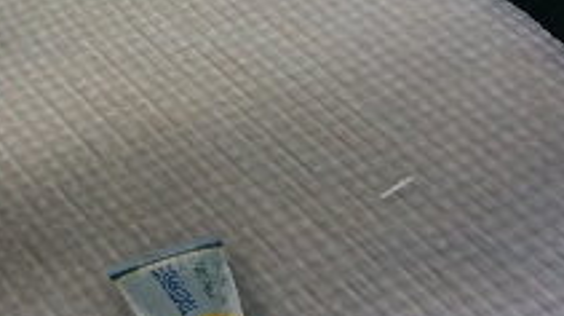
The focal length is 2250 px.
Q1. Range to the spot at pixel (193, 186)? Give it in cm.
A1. 103.5

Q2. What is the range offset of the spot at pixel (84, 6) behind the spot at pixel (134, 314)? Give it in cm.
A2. 22.3

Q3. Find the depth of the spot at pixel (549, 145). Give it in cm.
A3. 102.0

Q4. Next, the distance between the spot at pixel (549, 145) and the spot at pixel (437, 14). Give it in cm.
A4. 13.2

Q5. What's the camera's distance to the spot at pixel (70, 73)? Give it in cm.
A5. 113.2

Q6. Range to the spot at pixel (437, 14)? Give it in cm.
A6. 112.6

